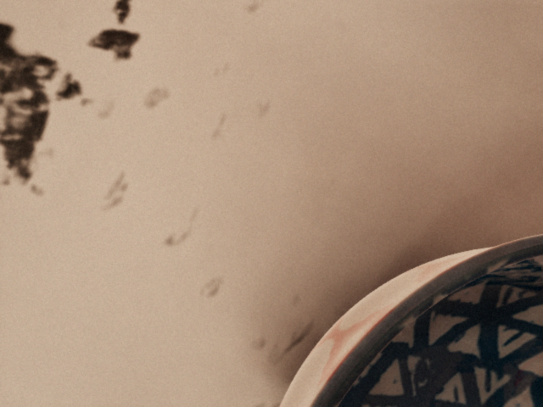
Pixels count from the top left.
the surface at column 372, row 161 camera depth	0.140 metres.
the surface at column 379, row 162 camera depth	0.141 metres.
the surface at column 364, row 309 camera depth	0.097 metres.
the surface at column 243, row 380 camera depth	0.135 metres.
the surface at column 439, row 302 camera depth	0.127 metres.
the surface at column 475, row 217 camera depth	0.151 metres.
